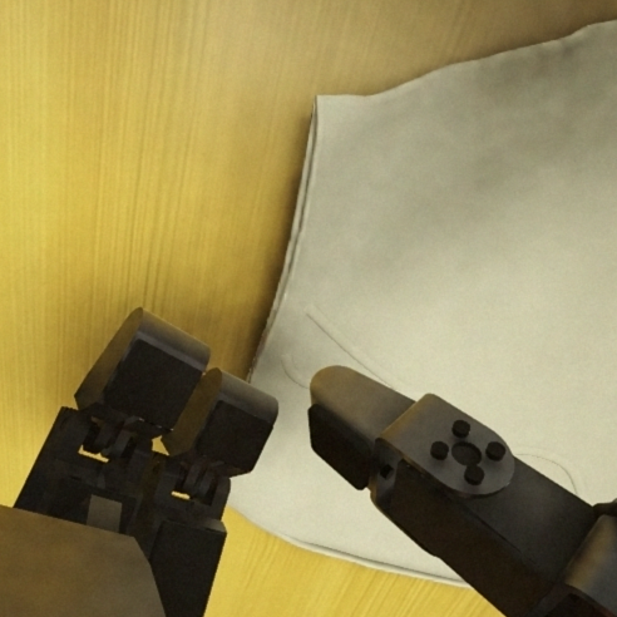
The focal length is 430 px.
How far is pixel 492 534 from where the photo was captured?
0.088 m

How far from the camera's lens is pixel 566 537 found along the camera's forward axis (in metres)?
0.087

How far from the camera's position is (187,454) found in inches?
4.59

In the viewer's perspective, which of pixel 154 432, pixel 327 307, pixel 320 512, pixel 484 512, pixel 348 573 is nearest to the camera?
pixel 484 512

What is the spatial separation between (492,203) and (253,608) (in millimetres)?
418

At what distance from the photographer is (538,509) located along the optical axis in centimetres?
9.1

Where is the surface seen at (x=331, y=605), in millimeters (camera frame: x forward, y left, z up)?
(410, -22, -296)

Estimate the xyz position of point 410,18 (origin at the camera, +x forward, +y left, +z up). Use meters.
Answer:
(0.232, -0.048, 0.141)

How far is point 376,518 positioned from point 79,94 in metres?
0.365

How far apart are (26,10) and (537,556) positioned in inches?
11.66

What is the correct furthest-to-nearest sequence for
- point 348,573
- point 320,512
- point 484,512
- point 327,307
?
point 348,573
point 320,512
point 327,307
point 484,512

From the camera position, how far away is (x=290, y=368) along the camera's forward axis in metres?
0.290

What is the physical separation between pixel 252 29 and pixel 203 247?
11.5 cm

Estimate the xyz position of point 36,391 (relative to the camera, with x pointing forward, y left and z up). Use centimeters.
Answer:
(29.4, 19.9, -6.2)

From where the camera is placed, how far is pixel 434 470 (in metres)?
0.094

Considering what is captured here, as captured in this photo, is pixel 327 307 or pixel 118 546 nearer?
pixel 118 546

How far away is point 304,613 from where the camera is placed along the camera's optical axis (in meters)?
0.413

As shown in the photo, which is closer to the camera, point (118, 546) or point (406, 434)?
point (118, 546)

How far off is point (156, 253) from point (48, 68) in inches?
4.22

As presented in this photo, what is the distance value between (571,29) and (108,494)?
29.2 cm

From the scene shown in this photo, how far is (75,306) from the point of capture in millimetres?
272

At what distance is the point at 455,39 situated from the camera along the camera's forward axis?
23.7cm

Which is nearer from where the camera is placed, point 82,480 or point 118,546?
point 118,546
